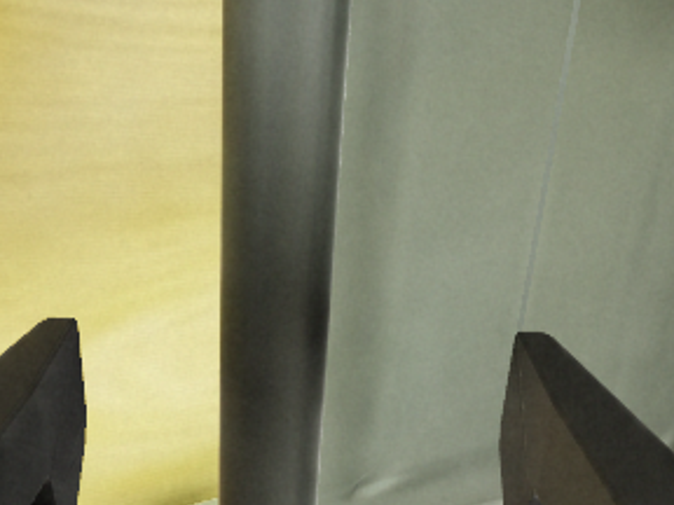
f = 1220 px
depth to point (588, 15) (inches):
6.5
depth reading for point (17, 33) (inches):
12.6
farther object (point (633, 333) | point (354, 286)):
point (633, 333)
